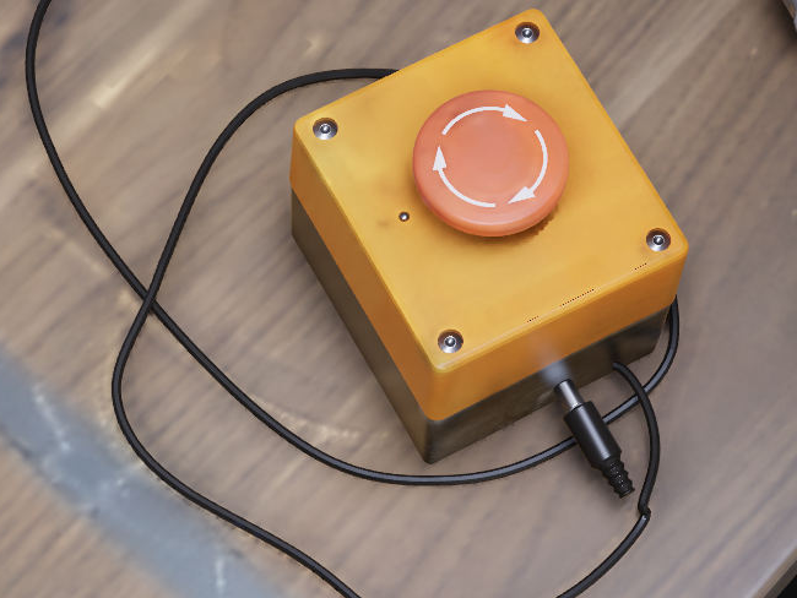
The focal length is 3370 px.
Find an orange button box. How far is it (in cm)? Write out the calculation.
Pixel: (470, 261)
Edges: (393, 73), (632, 483)
Span in the image = √((632 − 393)² + (483 − 73)²) = 475 px
Real span ≈ 11.9 cm
Depth = focal length × real span / span in the image = 3370 × 11.9 / 475 = 84.4 cm
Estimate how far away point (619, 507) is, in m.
0.857
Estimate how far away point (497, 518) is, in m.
0.857
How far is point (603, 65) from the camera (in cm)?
90.4
